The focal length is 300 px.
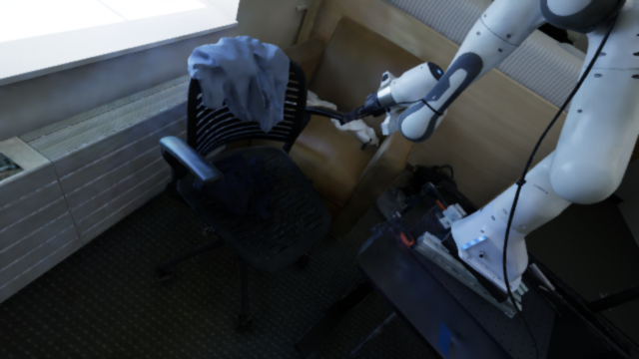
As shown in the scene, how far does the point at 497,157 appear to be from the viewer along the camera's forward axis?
178.8cm

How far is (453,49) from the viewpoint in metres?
1.579

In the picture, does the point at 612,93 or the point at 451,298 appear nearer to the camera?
the point at 612,93

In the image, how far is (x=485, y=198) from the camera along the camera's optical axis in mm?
1966

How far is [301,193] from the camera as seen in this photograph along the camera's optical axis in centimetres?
119.8

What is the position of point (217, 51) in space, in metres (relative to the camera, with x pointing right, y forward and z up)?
(-0.277, 0.812, 0.347)

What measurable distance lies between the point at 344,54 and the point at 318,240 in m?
1.056

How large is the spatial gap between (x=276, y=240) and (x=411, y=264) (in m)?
0.447

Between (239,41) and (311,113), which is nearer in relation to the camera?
(239,41)

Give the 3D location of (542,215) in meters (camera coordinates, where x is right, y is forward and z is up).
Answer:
(0.505, 0.678, -0.082)

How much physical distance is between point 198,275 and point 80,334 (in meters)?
0.413

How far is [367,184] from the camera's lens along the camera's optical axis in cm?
131.2

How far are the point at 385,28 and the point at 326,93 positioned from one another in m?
0.476

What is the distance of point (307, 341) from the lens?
1.207 metres

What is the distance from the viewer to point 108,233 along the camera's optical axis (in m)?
1.260

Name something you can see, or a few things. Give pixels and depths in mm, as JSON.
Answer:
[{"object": "black office chair", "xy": [185, 154], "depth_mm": 763}, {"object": "blue grey cloth", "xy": [245, 88], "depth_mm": 911}, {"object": "dark cloth", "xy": [244, 185], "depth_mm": 1023}]

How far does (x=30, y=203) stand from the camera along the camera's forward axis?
0.769 meters

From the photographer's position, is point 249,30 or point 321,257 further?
point 321,257
